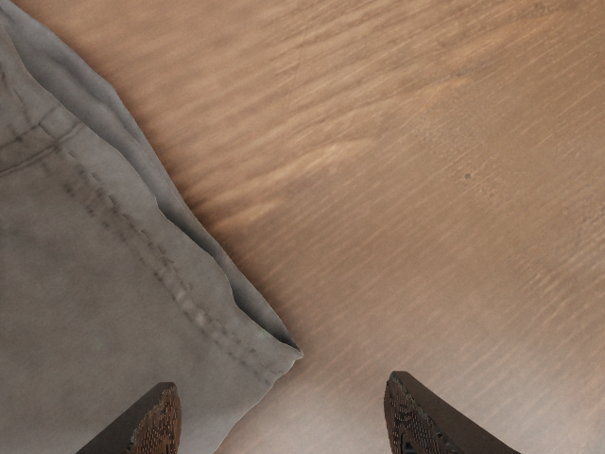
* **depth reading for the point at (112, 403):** 15 centimeters
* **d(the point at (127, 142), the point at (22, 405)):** 11 centimeters
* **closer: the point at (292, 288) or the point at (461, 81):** the point at (292, 288)
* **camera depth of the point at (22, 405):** 14 centimeters
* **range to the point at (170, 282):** 16 centimeters
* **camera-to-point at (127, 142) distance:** 17 centimeters
